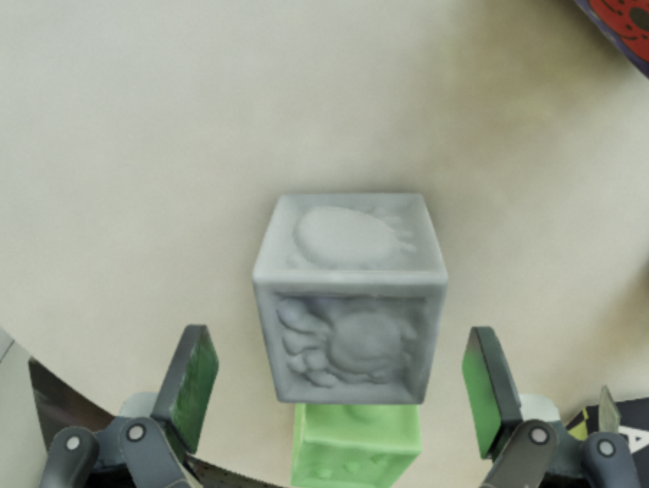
Estimate depth: the spot at pixel (407, 245). (in cm) Reply in plain English.
Close to 12.3 centimeters.
The spot at pixel (289, 45) from the grey block at pixel (318, 303), distance (cm)? Reply in plain English.
Roughly 8.5 centimeters.
Compute the depth of the spot at pixel (501, 20) in camera coordinates. (in cm) Reply in plain English.
The spot at pixel (501, 20) sits about 11.3 centimeters away.
